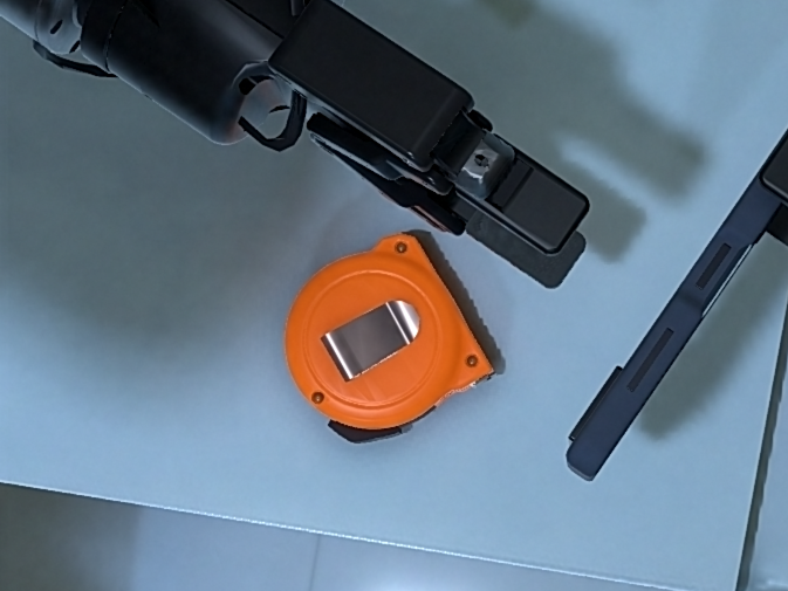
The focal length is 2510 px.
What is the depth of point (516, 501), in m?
0.966
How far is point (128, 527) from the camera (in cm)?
182.9
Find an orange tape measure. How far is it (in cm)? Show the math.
Position in the image: (345, 336)
Endpoints: (327, 265), (421, 417)
Size in pixels = √((421 − 327)² + (417 − 265)²) = 179 px
True size ≈ 6.7 cm
Depth = focal length × true size / size in pixels = 2510 × 6.7 / 179 = 93.9 cm
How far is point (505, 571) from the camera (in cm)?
182.5
